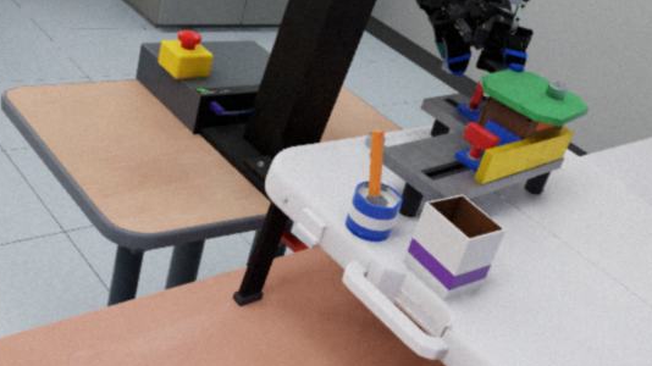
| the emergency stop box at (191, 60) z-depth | 129.8 cm |
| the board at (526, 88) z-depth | 92.0 cm |
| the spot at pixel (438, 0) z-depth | 86.5 cm |
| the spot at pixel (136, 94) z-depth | 138.6 cm |
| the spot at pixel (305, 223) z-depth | 84.4 cm |
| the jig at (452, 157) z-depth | 88.5 cm |
